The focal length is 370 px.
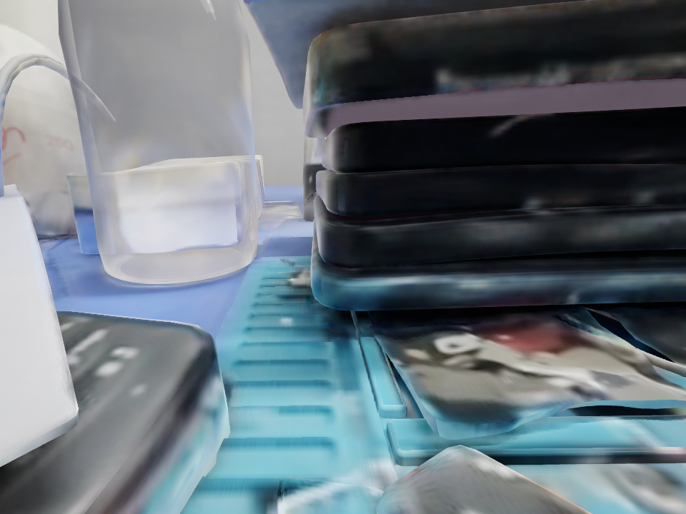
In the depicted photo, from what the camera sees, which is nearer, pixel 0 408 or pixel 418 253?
pixel 0 408

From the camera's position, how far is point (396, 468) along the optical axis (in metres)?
0.046

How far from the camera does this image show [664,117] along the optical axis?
0.252 feet

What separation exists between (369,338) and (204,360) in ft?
0.119

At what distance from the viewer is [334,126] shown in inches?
4.32

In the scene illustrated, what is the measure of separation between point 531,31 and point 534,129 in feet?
0.055

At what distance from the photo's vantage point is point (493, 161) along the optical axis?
77mm

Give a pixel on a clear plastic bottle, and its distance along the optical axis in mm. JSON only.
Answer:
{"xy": [180, 183], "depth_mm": 108}

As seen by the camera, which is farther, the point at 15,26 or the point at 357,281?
the point at 15,26

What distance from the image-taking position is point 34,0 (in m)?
0.154

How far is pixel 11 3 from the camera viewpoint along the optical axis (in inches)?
5.84

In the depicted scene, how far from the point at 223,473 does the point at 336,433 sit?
15mm

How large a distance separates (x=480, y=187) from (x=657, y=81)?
0.121 ft

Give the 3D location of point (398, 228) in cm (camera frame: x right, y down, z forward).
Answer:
(1.0, -0.6, 7.4)

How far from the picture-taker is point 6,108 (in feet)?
0.510

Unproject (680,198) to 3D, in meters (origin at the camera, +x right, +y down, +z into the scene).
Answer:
(0.063, -0.011, 0.079)

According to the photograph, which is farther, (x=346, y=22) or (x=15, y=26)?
(x=15, y=26)

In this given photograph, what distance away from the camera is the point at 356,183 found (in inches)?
2.94
